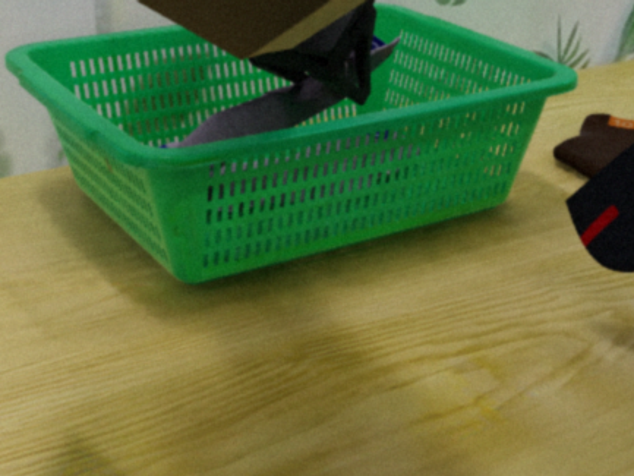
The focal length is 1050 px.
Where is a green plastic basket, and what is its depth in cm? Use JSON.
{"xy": [123, 166], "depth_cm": 67.1}
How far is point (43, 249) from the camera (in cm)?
73.8
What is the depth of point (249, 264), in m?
0.703
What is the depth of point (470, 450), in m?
0.542
